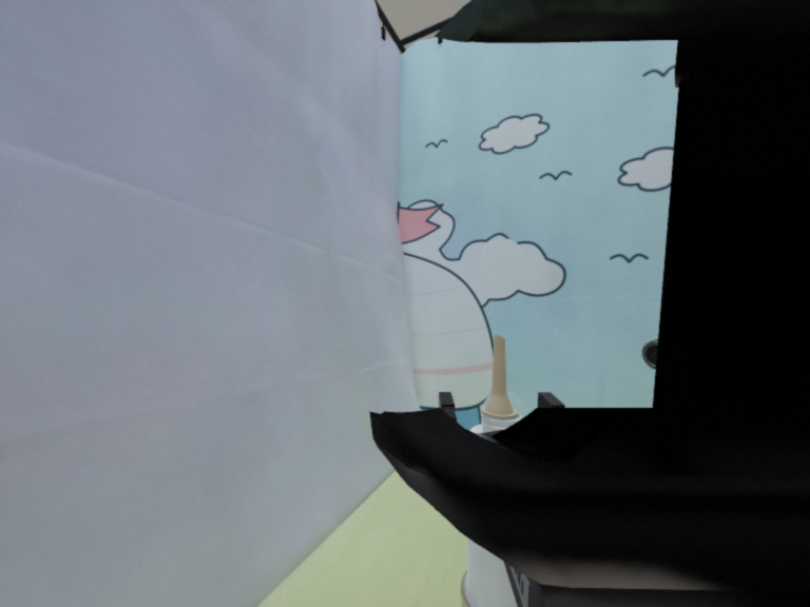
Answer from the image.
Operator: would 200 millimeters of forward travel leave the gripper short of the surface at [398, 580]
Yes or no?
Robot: No.
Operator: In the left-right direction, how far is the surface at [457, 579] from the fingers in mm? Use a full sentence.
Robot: I need to move sideways to line up with the surface at [457, 579], and the move is 3 millimeters left.
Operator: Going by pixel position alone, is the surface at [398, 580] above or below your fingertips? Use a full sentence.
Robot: The surface at [398, 580] appears below the fingertips in the shot.
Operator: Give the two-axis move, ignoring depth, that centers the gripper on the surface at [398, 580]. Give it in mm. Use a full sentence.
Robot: Centering the claw on the surface at [398, 580] means moving it 69 millimeters left and 255 millimeters down.
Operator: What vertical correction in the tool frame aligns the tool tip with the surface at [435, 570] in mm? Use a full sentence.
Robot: The up/down move of the end effector in its own frame that lines it up with the surface at [435, 570] is 256 millimeters down.
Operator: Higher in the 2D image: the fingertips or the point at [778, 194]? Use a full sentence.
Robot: The point at [778, 194] is higher in the 2D image.
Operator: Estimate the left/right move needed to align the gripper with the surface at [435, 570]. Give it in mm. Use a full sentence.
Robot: The arm's lateral step to align the jaws with the surface at [435, 570] is 27 millimeters left.
